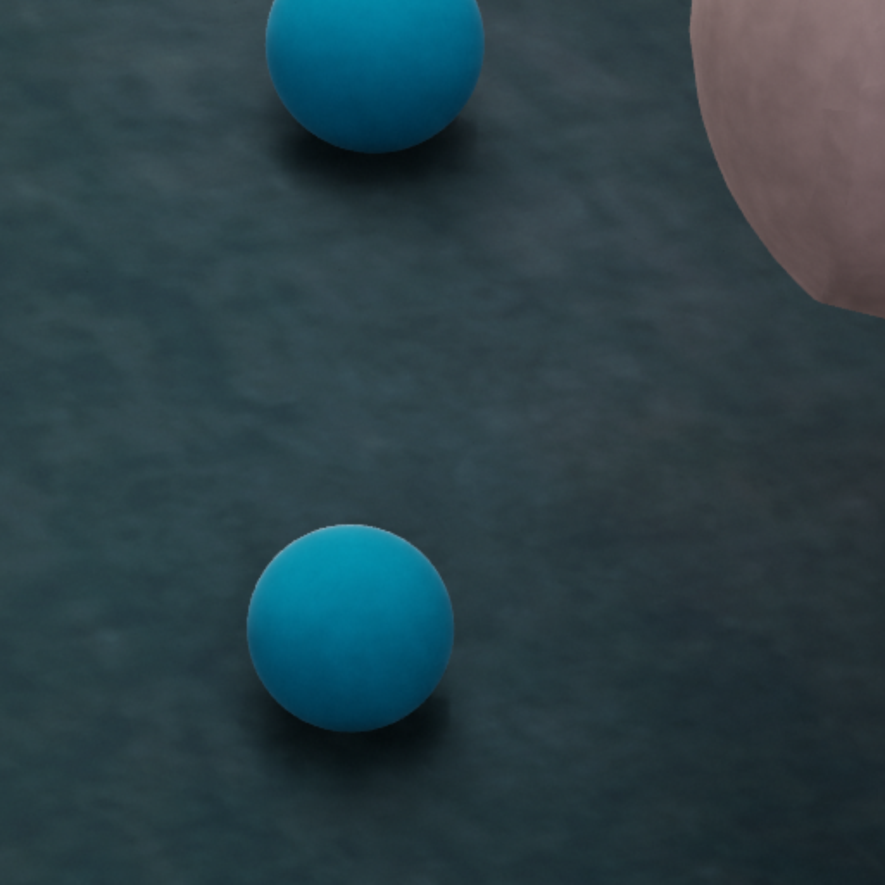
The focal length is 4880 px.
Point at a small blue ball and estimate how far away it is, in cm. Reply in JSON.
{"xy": [380, 654], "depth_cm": 116.0}
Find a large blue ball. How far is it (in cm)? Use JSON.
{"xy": [366, 45], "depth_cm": 135.7}
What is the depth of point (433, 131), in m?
1.381
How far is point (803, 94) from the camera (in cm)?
75.6
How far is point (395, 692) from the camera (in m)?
1.166
